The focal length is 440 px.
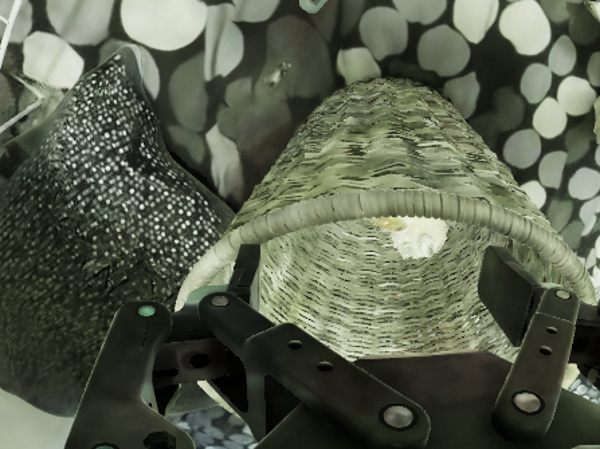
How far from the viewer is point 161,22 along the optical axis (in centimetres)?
40.3

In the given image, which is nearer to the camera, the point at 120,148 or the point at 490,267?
the point at 490,267

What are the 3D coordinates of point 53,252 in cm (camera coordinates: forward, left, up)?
(44.6, 27.6, -3.5)

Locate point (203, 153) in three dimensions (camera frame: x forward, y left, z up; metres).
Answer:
(0.493, 0.110, 0.080)

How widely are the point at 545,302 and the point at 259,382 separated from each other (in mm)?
81

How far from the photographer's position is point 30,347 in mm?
540

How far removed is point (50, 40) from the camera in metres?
0.432

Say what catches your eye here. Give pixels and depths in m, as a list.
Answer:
- white wire rack (18,3): 0.273 m

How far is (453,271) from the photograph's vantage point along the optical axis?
0.445m

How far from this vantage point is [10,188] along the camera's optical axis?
0.444m

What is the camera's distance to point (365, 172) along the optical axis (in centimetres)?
22.2

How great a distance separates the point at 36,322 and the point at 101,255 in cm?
17.4

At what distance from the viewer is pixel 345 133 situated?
27.8cm

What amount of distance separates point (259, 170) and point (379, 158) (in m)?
0.270

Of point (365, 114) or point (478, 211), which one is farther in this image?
point (365, 114)

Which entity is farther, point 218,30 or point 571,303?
point 218,30

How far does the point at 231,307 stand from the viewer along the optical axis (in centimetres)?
11.0
